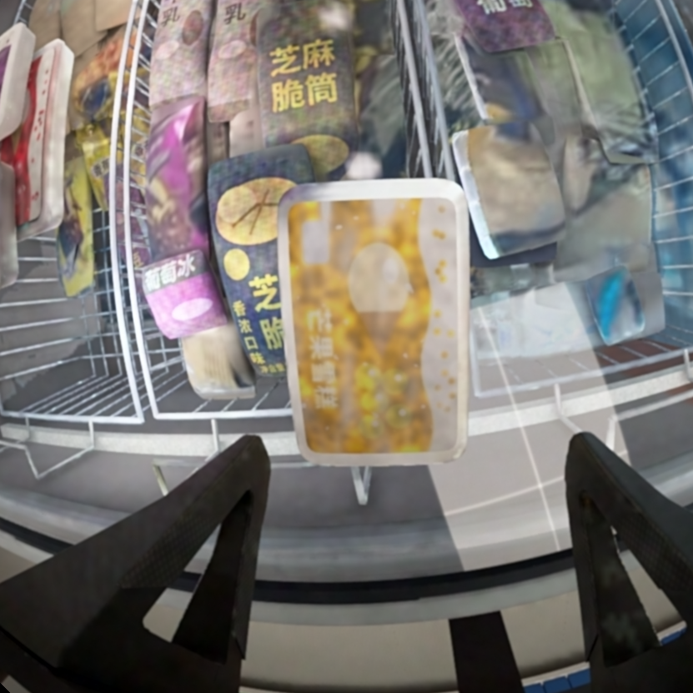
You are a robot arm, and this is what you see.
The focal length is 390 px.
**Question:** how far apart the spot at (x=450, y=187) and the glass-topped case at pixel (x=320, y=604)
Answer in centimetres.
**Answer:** 20 cm.

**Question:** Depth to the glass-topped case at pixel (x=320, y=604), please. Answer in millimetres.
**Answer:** 178 mm.

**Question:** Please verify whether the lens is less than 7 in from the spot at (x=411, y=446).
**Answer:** Yep.

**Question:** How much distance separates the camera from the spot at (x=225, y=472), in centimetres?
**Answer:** 8 cm.

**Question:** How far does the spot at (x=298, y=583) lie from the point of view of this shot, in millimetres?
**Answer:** 184 mm.

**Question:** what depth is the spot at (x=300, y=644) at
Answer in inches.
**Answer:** 47 in.

